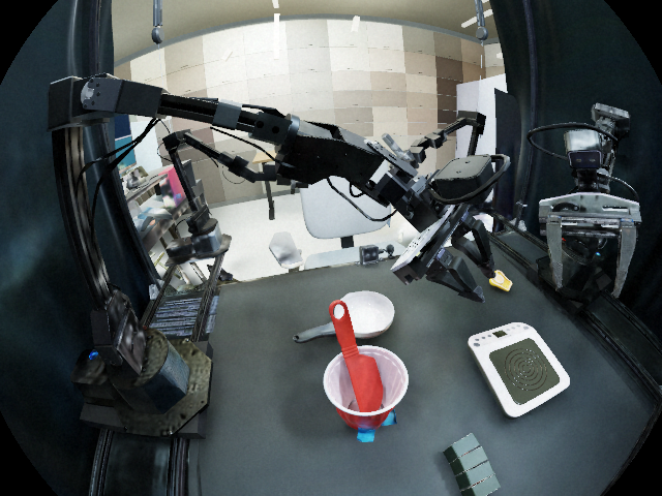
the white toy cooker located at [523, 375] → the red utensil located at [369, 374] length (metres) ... 0.262
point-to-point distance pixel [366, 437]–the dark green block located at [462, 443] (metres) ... 0.134
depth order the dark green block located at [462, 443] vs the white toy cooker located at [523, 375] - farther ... white toy cooker
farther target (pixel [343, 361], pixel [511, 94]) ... pixel [511, 94]
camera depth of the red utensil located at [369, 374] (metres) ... 0.304
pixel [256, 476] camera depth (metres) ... 0.236
